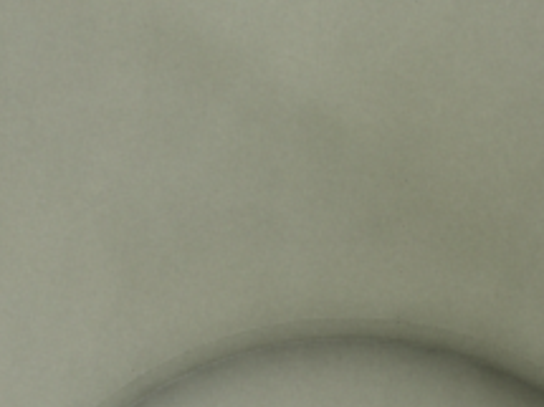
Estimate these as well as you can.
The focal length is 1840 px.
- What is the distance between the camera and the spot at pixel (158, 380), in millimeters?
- 153 millimeters
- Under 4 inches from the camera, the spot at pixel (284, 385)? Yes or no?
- No
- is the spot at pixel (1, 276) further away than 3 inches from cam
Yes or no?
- Yes
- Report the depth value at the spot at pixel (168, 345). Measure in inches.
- 5.9 inches
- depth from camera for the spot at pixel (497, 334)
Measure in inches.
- 5.9 inches
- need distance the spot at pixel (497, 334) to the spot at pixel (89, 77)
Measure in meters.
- 0.044 meters
